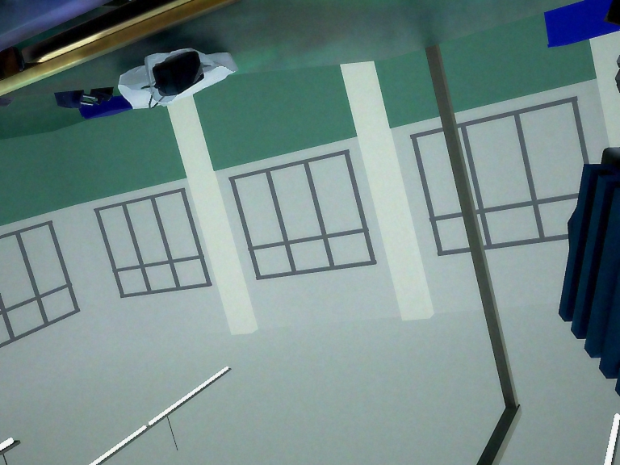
How far does the camera sit from point column 123, row 22? Give it in centimeters.
Approx. 62.9 centimetres.
Find the real distance, not the image one, between the bagged adapter @ column 167, row 74 and point column 187, row 23. Give it in centimeters.
Approx. 10.2 centimetres.
How far is the bagged adapter @ column 167, row 74 from where the picture was taken? Give it in centimeters.
Approx. 73.0 centimetres.
Which of these is closer to the viewer: point column 392, row 20 or point column 48, row 60?
Point column 48, row 60.
